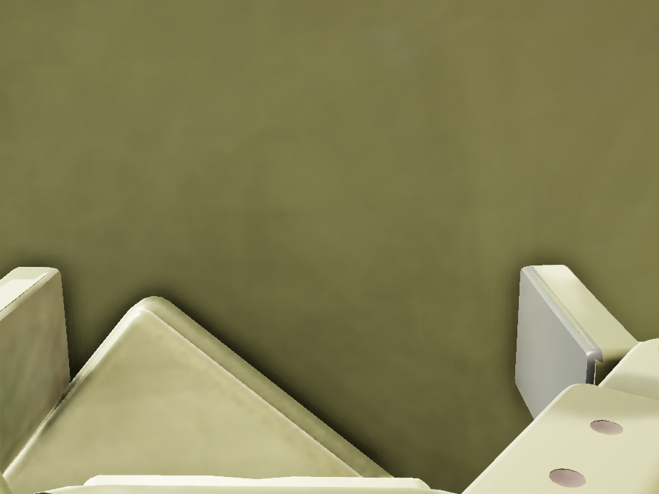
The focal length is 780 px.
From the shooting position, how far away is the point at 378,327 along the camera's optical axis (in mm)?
148

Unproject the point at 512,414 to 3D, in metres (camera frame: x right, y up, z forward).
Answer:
(0.035, -0.032, 0.150)

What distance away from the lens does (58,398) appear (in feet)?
0.420

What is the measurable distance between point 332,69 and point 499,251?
4.6cm

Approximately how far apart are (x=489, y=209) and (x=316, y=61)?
0.140ft

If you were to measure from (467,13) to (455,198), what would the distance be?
0.034 meters

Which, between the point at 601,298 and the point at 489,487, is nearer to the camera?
the point at 489,487

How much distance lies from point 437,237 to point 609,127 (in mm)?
39

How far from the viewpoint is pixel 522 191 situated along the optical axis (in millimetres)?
147

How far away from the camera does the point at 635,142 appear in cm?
14.7

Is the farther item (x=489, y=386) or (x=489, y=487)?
(x=489, y=386)

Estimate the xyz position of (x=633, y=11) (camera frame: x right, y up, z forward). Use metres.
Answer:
(0.057, 0.044, 0.146)

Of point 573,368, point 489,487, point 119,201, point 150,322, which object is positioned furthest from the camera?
point 119,201

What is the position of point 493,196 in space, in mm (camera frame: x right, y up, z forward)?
(31, 9, 147)

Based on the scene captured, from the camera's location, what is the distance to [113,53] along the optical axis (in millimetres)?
142

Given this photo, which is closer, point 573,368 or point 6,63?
point 573,368

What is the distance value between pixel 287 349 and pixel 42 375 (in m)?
0.045

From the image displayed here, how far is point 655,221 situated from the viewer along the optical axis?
149mm

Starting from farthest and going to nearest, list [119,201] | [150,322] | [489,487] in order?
[119,201]
[150,322]
[489,487]

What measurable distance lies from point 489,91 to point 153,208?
0.066 meters

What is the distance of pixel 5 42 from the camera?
14.1cm

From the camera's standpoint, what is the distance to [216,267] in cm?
14.6

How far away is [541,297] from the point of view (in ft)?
0.378
